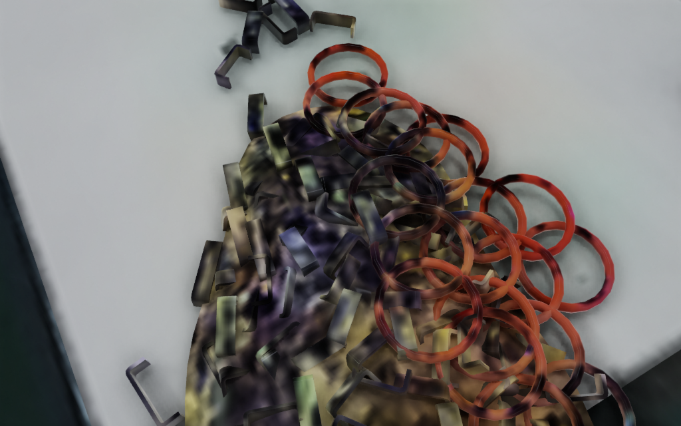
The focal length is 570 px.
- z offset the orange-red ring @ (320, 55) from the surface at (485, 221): 3 cm
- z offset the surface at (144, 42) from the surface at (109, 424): 5 cm
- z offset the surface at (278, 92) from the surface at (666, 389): 4 cm
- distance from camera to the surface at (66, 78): 17 cm
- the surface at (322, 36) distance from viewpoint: 18 cm
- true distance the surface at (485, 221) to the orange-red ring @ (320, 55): 7 cm
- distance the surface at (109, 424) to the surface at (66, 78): 10 cm
